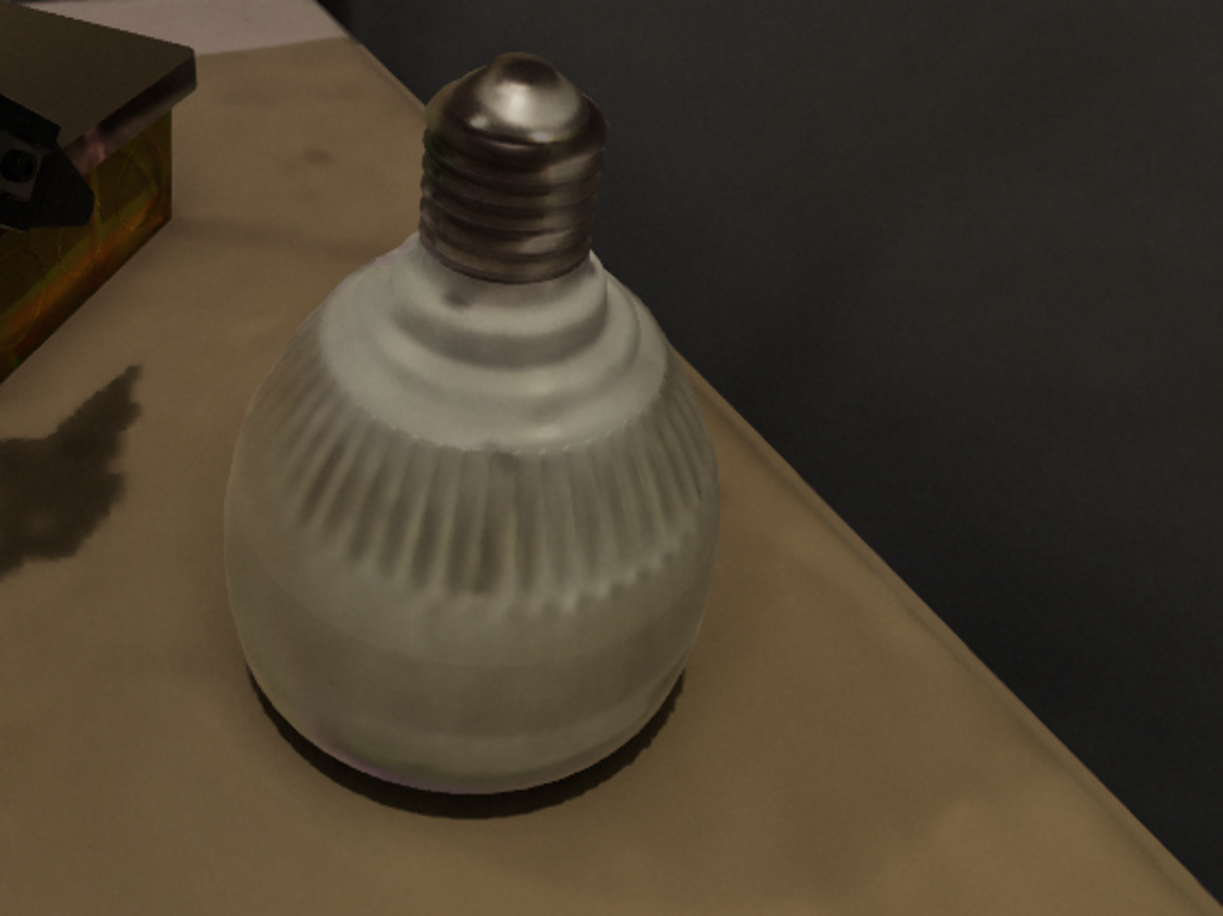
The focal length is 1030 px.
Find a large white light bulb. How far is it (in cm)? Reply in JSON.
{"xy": [427, 603], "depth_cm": 14.6}
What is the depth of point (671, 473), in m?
0.16
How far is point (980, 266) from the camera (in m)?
0.24
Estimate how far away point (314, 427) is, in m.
0.15
